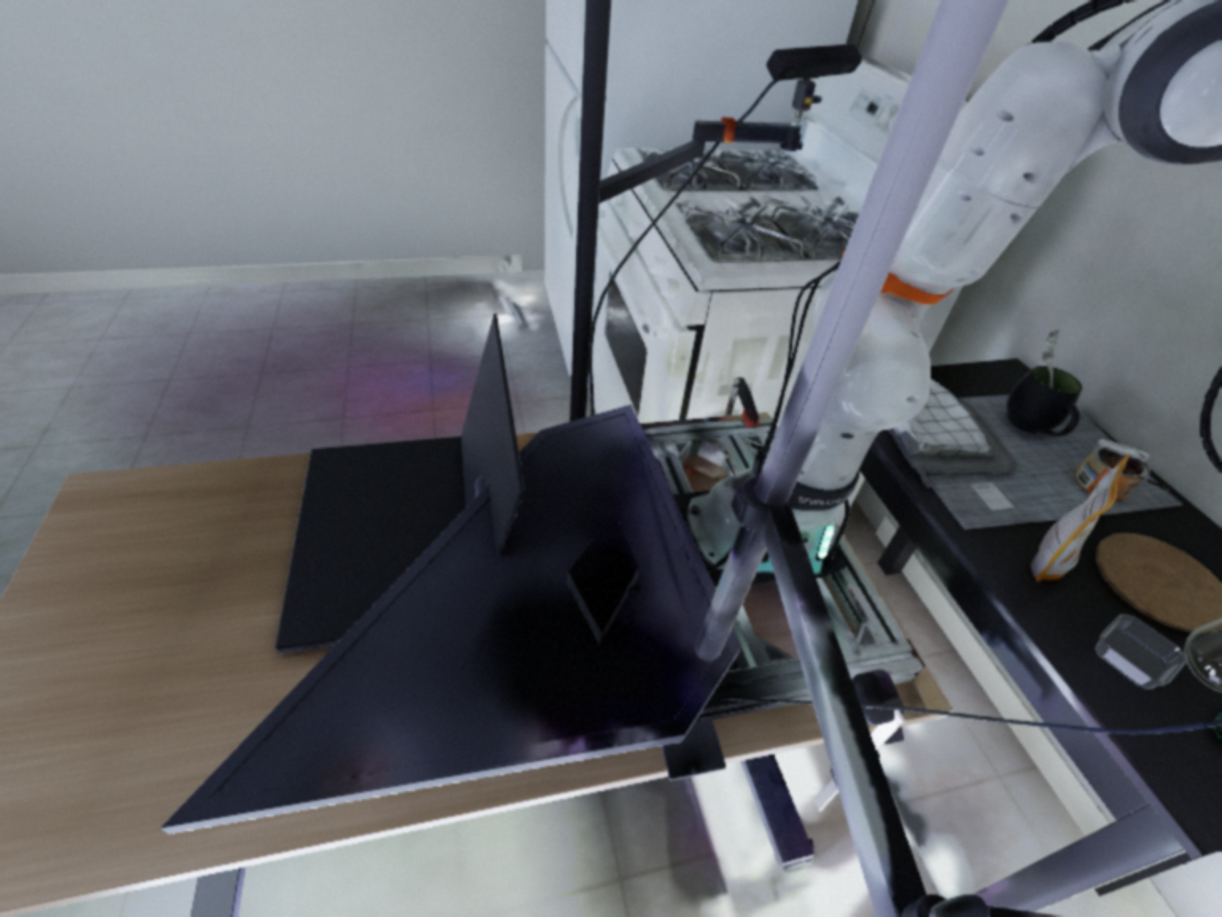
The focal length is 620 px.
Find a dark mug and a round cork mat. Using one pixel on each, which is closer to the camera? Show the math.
Dark mug: pixel (1022, 408), depth ≈ 118.4 cm
Round cork mat: pixel (1170, 589), depth ≈ 94.6 cm
Comparison: 94.6 < 118.4
Closer to the camera: round cork mat
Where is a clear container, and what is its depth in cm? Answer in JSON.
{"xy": [1127, 642], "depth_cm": 88.1}
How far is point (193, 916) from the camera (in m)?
1.077
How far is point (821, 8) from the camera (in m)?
1.662
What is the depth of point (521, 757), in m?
0.576
